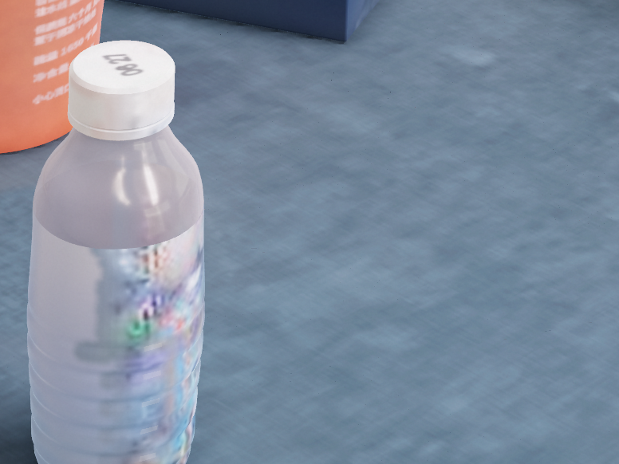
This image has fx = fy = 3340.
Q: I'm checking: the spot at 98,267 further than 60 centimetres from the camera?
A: Yes
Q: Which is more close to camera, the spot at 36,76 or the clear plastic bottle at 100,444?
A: clear plastic bottle at 100,444
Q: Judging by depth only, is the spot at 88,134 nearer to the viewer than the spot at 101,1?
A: Yes
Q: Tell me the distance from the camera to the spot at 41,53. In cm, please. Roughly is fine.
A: 128
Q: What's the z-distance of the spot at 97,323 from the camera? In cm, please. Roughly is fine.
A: 107
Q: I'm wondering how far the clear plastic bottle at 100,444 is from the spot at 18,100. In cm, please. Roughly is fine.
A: 24
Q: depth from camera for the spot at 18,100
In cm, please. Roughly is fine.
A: 129
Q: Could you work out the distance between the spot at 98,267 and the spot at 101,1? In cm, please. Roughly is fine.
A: 27
